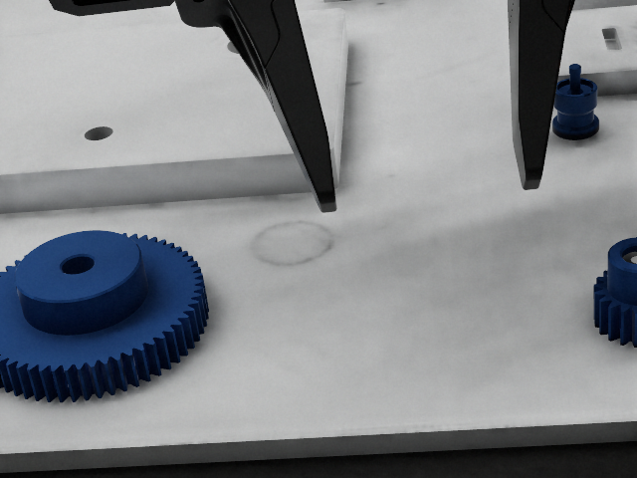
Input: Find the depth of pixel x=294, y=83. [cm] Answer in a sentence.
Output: I'd estimate 32.6 centimeters.
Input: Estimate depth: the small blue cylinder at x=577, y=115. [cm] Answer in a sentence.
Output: The camera is 42.0 centimeters from the small blue cylinder at x=577, y=115.
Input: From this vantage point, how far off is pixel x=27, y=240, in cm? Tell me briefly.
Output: 41.0 centimeters.
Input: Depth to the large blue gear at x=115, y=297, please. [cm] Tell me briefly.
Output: Estimated at 34.7 centimeters.
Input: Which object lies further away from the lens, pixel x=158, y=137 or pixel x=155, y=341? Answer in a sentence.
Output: I'd go with pixel x=158, y=137.
